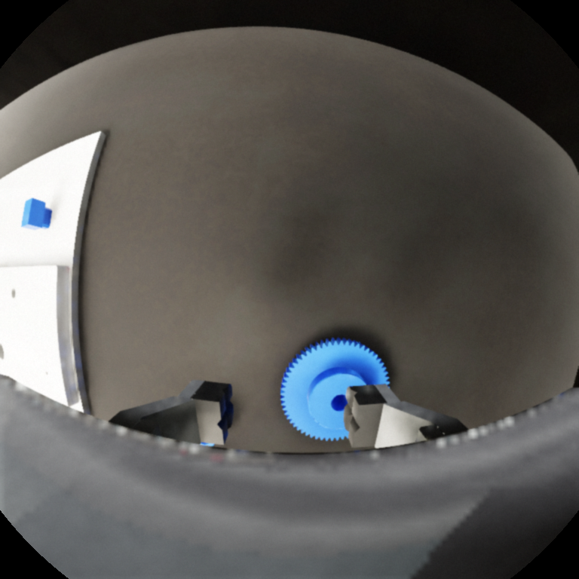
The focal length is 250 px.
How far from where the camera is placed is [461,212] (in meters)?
0.139

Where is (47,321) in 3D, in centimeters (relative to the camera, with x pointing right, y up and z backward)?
(-17.3, -2.3, -11.9)

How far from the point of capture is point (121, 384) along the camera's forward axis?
0.459 feet

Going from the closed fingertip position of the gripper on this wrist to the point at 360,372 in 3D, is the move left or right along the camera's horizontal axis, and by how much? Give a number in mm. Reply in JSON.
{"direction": "right", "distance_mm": 39}

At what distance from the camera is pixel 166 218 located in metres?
0.140

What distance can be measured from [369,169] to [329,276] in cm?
7.3

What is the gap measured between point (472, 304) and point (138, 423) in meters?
0.187

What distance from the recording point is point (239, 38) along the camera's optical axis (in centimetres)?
14.1

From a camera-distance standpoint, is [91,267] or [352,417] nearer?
[352,417]

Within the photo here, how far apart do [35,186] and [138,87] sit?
13.2 centimetres

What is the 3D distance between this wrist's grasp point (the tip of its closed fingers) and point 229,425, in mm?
24

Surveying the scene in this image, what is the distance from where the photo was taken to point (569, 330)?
0.453 ft

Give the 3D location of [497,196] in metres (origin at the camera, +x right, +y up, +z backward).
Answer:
(0.162, 0.073, -0.139)

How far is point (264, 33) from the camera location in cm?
14.0

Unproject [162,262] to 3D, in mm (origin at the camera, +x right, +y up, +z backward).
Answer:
(-78, 16, -140)

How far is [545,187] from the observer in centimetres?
13.9

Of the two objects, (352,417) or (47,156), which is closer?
(352,417)

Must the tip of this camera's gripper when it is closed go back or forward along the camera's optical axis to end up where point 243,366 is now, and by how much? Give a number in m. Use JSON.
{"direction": "forward", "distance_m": 0.051}

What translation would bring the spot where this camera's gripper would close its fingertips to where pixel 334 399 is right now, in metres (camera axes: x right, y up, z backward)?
(0.026, -0.021, -0.045)

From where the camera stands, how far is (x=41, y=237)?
13.3 centimetres

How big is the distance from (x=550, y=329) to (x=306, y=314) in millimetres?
232

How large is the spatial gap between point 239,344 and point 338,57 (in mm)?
231

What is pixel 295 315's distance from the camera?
0.139m

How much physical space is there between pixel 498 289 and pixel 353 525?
0.621 feet
